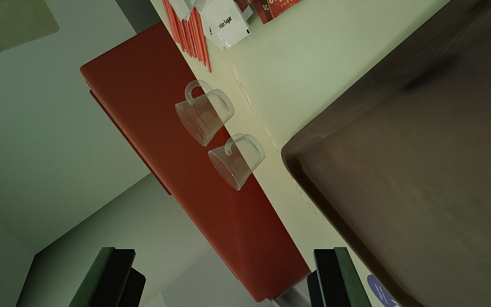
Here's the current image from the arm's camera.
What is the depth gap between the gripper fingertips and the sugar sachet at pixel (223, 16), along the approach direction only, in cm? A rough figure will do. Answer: about 22 cm
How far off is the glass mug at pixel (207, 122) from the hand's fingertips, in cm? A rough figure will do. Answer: about 35 cm
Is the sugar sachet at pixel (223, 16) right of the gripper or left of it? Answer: left
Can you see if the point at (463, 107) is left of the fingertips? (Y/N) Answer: N
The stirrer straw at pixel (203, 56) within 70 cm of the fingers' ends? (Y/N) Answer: Y
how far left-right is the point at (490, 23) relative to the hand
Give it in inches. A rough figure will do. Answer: right: 5 in
